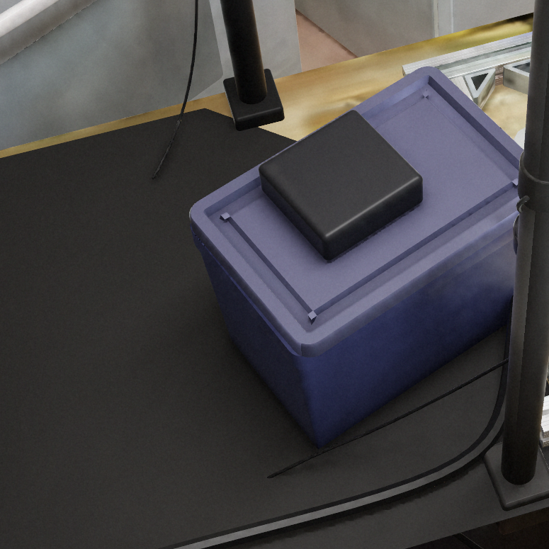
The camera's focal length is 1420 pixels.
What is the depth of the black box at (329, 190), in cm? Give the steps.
Actual size ≈ 11.9 cm
Edges: (287, 218), (394, 149)
Size in pixels = √((394 − 287)² + (218 − 149)²) = 127 px
Depth = focal length × actual size / size in pixels = 1420 × 11.9 / 127 = 133.1 cm
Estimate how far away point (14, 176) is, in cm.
166.5
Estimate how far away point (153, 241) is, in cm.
160.8
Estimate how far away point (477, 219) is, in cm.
133.5
